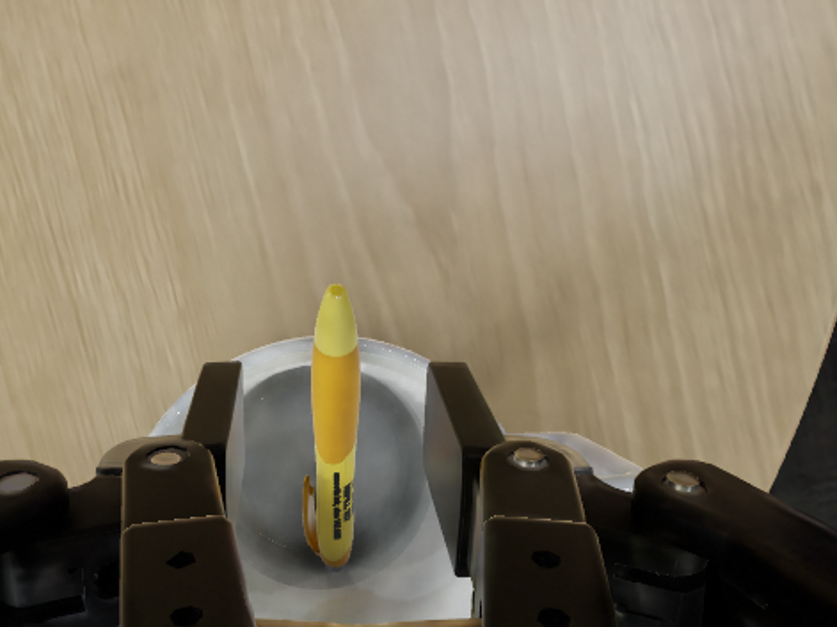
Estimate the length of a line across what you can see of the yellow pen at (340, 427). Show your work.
Actual size ~ 1.0 cm
Edge pixels: (312, 426), (356, 429)
Apparent size = sqrt((356 - 312)**2 + (429 - 426)**2) = 44 px
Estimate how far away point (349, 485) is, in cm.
21.9
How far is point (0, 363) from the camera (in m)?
0.276
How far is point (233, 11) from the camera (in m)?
0.271
